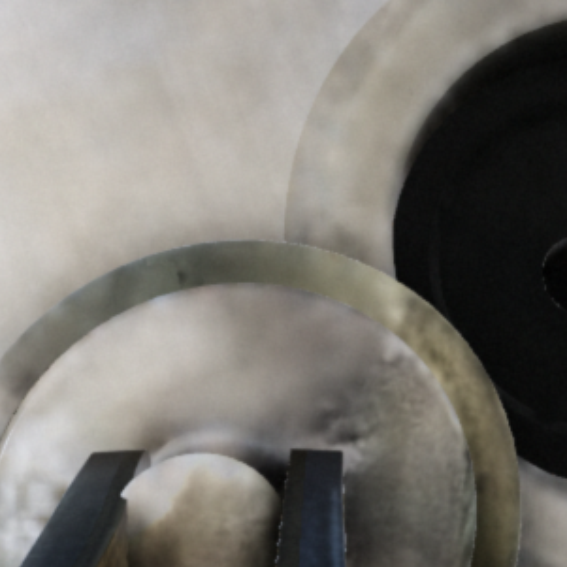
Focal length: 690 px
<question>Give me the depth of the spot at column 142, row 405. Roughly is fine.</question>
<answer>It's 10 centimetres away.</answer>
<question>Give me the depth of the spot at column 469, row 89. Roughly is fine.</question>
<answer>It's 14 centimetres away.</answer>
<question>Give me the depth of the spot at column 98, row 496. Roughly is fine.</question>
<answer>It's 8 centimetres away.</answer>
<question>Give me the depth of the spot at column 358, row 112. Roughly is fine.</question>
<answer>It's 12 centimetres away.</answer>
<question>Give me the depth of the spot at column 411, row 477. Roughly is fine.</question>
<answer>It's 9 centimetres away.</answer>
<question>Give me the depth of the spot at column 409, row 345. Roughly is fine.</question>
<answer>It's 10 centimetres away.</answer>
